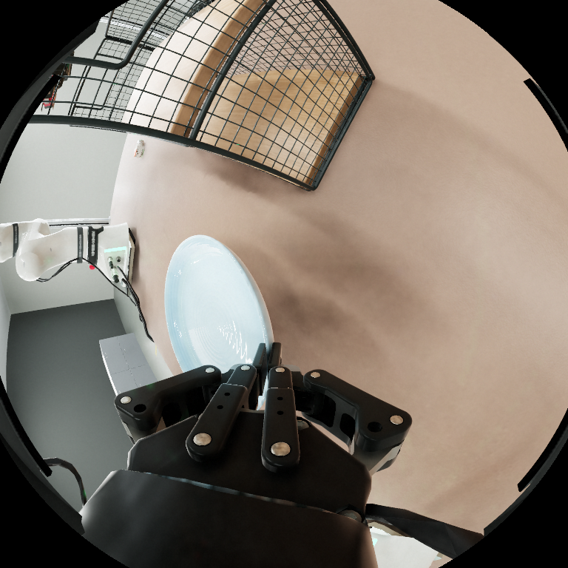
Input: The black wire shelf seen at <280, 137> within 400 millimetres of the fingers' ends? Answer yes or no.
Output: Yes
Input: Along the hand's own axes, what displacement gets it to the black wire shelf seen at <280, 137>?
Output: 2 millimetres right; 210 millimetres up; 92 millimetres forward
